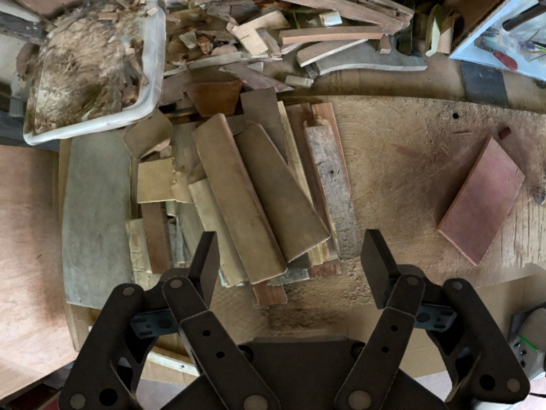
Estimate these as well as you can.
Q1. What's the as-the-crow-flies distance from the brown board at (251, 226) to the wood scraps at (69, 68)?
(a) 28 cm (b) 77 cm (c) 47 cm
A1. c

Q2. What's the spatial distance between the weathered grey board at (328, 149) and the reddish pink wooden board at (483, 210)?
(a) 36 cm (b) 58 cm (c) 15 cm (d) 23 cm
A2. a

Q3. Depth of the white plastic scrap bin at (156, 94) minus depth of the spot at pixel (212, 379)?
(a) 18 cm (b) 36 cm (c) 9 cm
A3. b

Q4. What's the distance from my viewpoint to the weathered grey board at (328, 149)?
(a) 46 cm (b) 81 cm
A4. a

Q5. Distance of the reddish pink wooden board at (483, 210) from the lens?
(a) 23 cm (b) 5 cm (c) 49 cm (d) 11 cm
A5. c

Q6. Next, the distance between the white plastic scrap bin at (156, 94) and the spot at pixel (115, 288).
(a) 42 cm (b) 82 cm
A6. a

